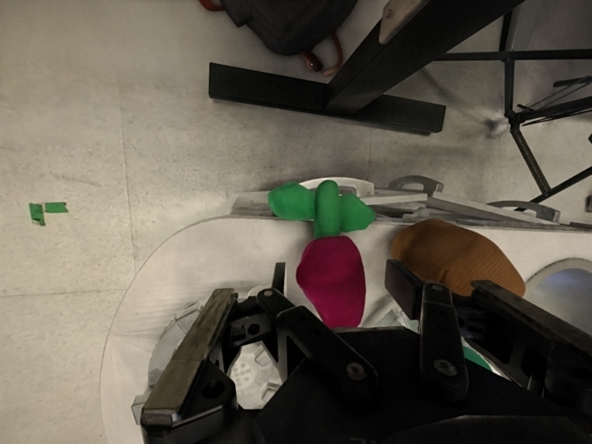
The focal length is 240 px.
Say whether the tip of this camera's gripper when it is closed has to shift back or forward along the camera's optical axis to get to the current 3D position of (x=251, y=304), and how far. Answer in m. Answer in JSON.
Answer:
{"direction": "back", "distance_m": 0.054}

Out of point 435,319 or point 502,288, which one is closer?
point 435,319

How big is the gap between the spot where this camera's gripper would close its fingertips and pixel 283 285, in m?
0.05

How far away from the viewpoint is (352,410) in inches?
2.48

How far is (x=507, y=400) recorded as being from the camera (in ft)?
0.21

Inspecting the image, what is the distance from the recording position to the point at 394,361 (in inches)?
3.09

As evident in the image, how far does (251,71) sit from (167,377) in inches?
23.92

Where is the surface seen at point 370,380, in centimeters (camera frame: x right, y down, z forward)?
(2.0, 4.2, 6.4)

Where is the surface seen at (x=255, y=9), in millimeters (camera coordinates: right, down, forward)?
(-85, -443, 501)

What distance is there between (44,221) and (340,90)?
0.70 m

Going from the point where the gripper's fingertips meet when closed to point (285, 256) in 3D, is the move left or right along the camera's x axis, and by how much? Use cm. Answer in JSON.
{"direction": "left", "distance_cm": 3.5}

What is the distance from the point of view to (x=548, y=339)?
83 millimetres

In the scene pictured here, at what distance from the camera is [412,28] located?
273 millimetres

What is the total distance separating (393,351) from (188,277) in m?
0.15

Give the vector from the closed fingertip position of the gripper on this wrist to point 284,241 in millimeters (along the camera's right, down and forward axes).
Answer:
(-36, -18, 23)

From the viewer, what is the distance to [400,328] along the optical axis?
95 millimetres

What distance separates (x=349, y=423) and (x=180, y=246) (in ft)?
0.52

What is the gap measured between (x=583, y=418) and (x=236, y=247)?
0.18 m

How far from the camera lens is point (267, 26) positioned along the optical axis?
0.51m

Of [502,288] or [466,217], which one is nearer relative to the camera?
[502,288]

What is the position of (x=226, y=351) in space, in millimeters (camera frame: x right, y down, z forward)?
(-32, 59, 111)

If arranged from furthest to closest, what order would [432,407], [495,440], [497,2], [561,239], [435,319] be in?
[561,239]
[497,2]
[435,319]
[432,407]
[495,440]

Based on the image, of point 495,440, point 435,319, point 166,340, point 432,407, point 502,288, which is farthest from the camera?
point 166,340

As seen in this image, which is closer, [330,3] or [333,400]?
[333,400]

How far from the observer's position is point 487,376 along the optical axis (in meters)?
0.07

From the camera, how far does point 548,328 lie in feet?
0.27

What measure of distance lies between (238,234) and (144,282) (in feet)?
0.25
